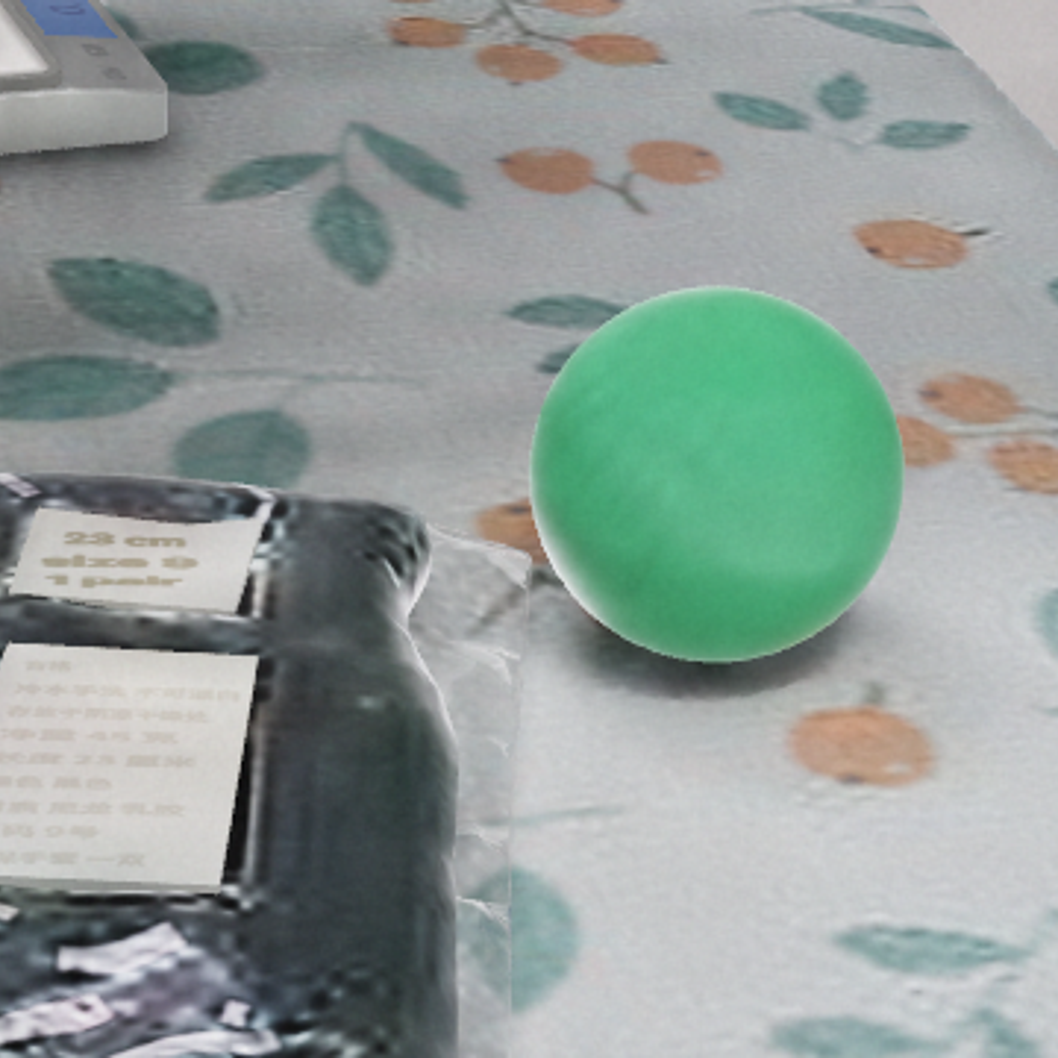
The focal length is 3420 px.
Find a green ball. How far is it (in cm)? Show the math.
Pixel: (727, 518)
Opposite edges: (585, 342), (848, 606)
Size in pixels = √((848 - 585)² + (606 - 342)²) = 373 px
Real size ≈ 6.0 cm
Distance from the camera = focal length · real size / size in pixels = 3420 · 6.0 / 373 = 55.0 cm
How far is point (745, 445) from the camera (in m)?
0.534
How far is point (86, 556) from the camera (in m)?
0.545
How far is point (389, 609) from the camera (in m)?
0.544
